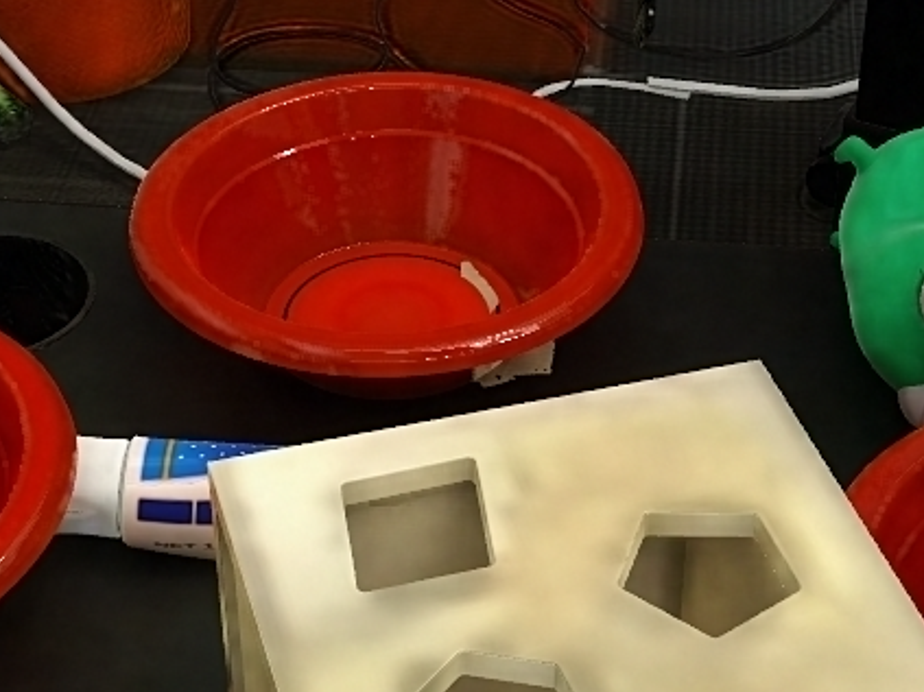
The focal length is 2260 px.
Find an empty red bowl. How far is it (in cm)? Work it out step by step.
Location: (477, 173)
Endpoints: (128, 235), (642, 235)
Apparent size = 642 - 128 = 514 px
Real size ~ 17.2 cm
Distance from the camera = focal length * real size / apparent size = 2260 * 17.2 / 514 = 75.6 cm
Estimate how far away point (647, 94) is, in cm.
232.8
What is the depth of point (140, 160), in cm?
220.8
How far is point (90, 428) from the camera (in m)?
0.755
